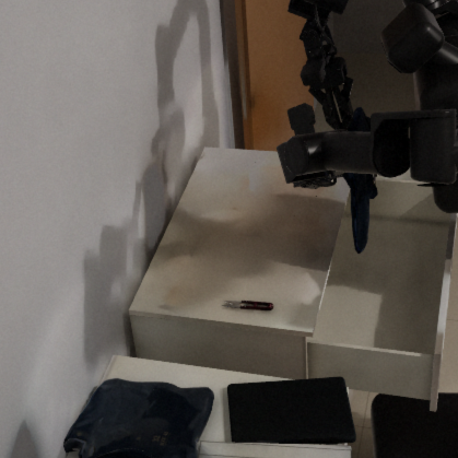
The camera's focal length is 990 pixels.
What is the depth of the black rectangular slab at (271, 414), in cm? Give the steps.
True span ≈ 25.2 cm
Opposite edges: (229, 417), (350, 409)
Span in pixels = sqrt((350 - 229)^2 + (417 - 409)^2) = 121 px
Distance = focal length * true span / span in pixels = 990 * 25.2 / 121 = 206.2 cm
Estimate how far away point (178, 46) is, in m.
2.611
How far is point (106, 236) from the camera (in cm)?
220.9
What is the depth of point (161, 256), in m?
2.494
